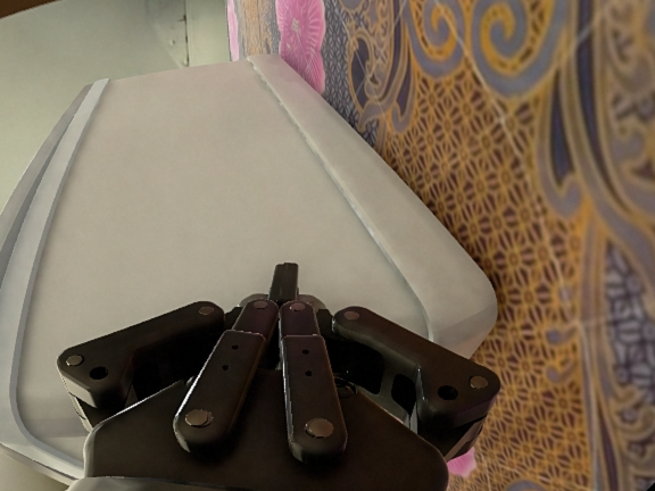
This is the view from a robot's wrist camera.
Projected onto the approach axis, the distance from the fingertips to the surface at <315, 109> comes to 21.5 cm.
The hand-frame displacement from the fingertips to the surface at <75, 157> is 21.3 cm to the left, 4.7 cm up and 13.6 cm forward.
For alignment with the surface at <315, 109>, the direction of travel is right.
